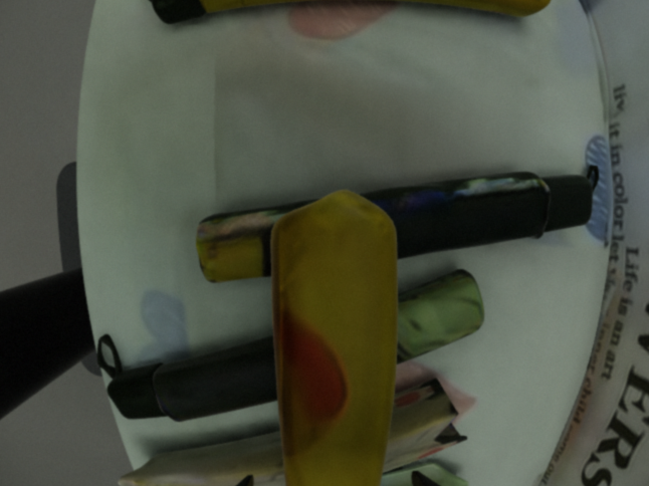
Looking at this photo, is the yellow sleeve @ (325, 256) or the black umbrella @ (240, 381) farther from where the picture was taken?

the black umbrella

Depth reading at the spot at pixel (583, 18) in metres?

0.191 m

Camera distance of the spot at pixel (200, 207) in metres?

0.203 m

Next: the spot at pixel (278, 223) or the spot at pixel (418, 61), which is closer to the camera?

the spot at pixel (278, 223)

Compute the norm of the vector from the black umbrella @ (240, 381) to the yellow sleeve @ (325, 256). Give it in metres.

0.106 m

